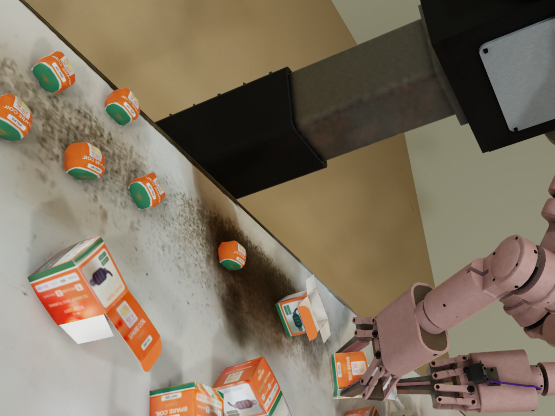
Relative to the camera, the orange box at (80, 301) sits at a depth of 534 millimetres.
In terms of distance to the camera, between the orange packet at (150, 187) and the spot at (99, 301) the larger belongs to the orange packet at (150, 187).
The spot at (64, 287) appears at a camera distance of 534 millimetres.
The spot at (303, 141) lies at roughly 1128 millimetres from the camera.
